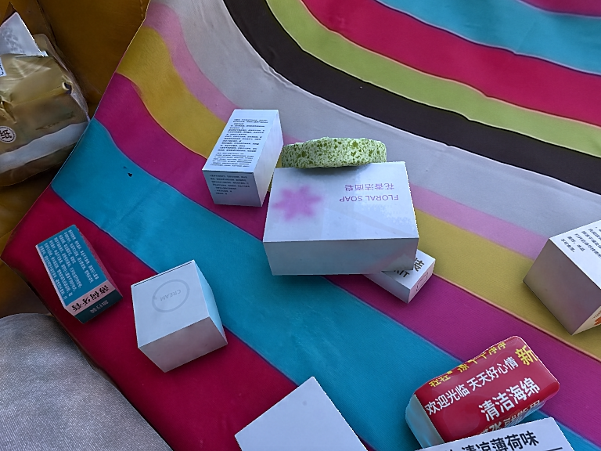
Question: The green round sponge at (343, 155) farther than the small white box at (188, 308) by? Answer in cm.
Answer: Looks like 3.5 cm.

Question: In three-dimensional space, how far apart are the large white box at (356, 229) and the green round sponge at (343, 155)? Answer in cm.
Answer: I get 5.6 cm.

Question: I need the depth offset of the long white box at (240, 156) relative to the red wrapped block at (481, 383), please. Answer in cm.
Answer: It's 13.0 cm deeper.

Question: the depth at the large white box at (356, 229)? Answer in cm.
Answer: I'd say 21.5 cm.

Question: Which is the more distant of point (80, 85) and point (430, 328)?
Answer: Point (80, 85) is further away.

